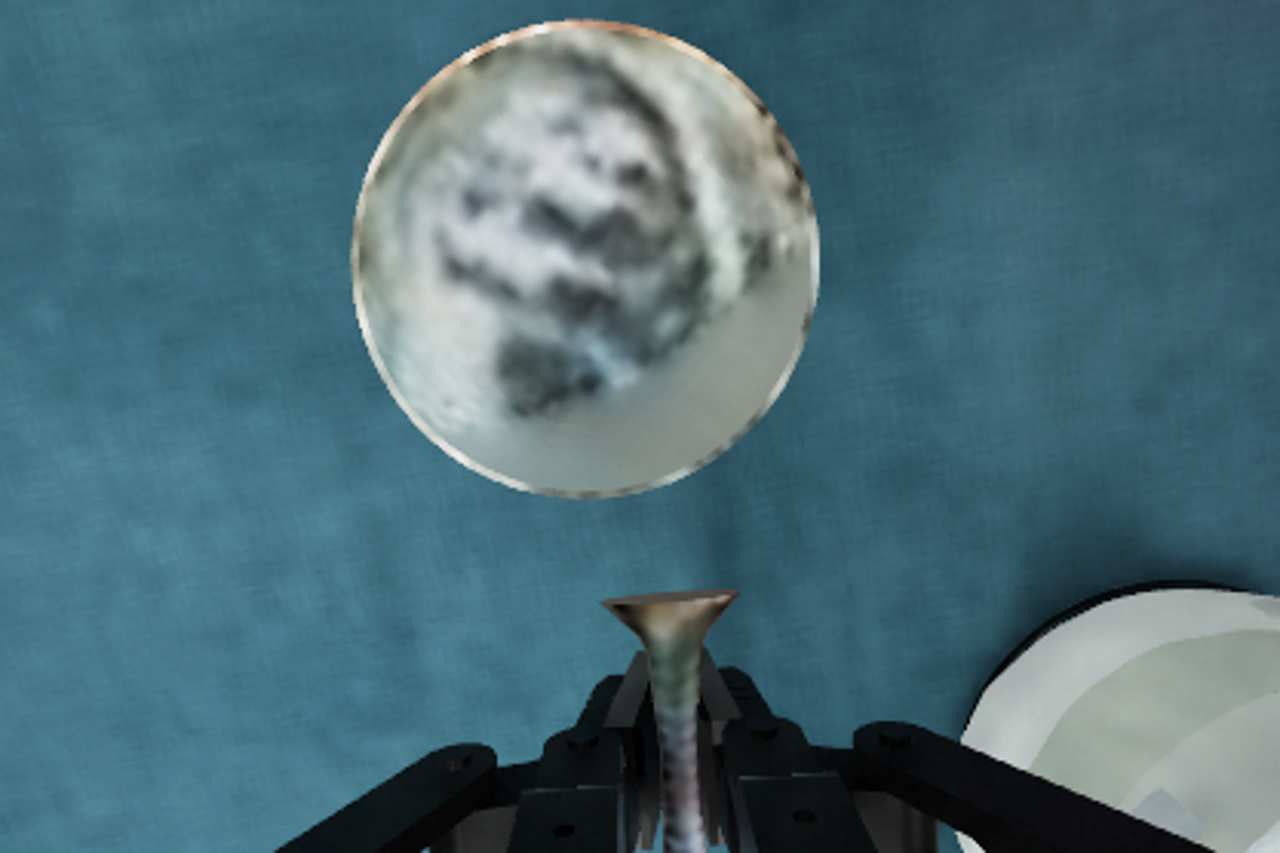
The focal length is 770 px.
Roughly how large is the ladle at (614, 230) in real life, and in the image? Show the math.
Real size ≈ 7.4 cm
Edge pixels: (419, 426), (753, 92)
Size in the image = √((753 − 419)² + (426 − 92)²) = 472 px
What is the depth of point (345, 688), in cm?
26.0
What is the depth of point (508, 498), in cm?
24.6
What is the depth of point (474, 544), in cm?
24.9
